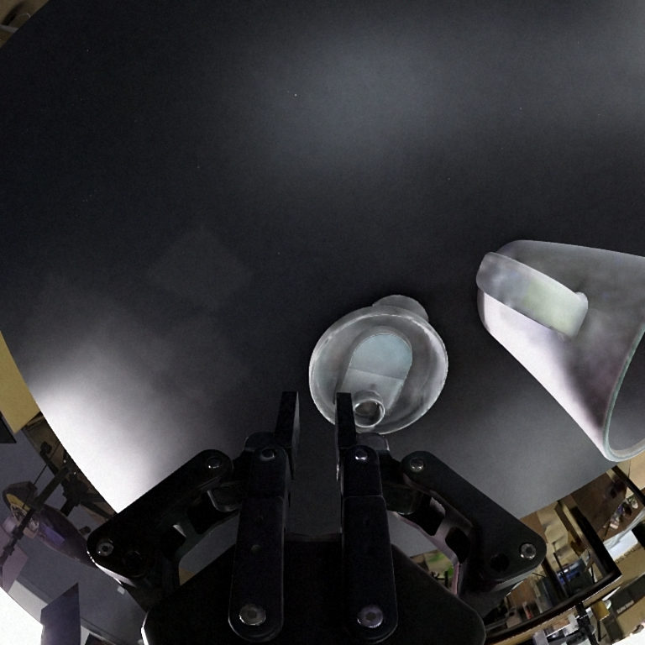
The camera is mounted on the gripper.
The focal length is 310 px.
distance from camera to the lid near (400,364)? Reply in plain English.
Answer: Measured from the camera, the lid near (400,364) is 192 mm away.
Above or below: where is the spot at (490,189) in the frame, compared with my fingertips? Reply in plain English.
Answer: In the frame, the spot at (490,189) is above the fingertips.
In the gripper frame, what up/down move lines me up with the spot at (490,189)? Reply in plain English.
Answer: The up/down move of the end effector in its own frame that lines it up with the spot at (490,189) is 108 mm up.
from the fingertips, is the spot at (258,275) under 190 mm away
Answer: yes
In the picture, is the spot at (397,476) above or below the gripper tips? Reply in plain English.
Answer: The spot at (397,476) appears below the gripper tips in the picture.
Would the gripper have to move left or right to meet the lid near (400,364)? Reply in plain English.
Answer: The lid near (400,364) lies to the gripper's right.
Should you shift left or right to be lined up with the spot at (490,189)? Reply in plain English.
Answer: In the photo, the spot at (490,189) is found to the right of the gripper.
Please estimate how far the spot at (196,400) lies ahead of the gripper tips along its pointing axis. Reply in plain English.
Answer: The fingertips would draw level with the spot at (196,400) after a forward move of 57 mm.
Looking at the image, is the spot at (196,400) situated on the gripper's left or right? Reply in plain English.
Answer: In the photo, the spot at (196,400) is found to the left of the gripper.
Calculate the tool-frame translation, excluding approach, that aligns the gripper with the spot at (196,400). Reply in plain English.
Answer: The alignment correction needed for the spot at (196,400) in the gripper frame is 89 mm left and 40 mm down.
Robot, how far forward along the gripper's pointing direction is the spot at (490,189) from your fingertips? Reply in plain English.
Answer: The forward distance from the fingertips along the tool axis to the spot at (490,189) is 62 mm.
